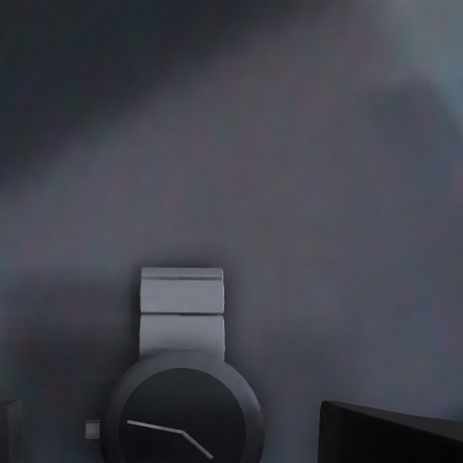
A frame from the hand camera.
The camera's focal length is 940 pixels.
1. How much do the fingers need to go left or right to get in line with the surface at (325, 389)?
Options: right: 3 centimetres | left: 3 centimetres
right: 3 centimetres
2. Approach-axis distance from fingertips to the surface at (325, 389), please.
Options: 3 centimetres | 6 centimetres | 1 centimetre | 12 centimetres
3 centimetres
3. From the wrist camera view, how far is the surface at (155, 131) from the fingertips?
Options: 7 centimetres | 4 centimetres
7 centimetres
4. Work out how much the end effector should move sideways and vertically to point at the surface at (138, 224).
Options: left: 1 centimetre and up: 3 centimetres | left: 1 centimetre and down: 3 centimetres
left: 1 centimetre and up: 3 centimetres
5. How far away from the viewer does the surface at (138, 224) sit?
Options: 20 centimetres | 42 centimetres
20 centimetres
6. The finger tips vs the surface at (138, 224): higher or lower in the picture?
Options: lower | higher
lower
